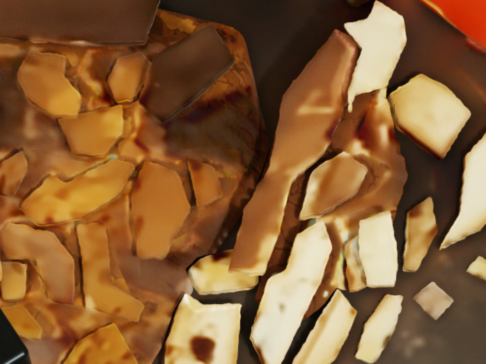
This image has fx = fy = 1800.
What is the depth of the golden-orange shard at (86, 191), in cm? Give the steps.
Real size ~ 7.1 cm
Edges: (21, 209), (128, 180)
Apparent size = sqrt((128 - 21)**2 + (209 - 180)**2) = 111 px
Distance from the camera = focal length * real size / apparent size = 1800 * 7.1 / 111 = 115.1 cm
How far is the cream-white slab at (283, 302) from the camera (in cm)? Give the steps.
Real size ~ 9.8 cm
Edges: (258, 355), (323, 220)
Apparent size = sqrt((323 - 258)**2 + (355 - 220)**2) = 150 px
Distance from the camera = focal length * real size / apparent size = 1800 * 9.8 / 150 = 117.6 cm
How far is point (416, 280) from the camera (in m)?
1.187
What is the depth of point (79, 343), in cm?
114.2
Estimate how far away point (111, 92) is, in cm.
117.4
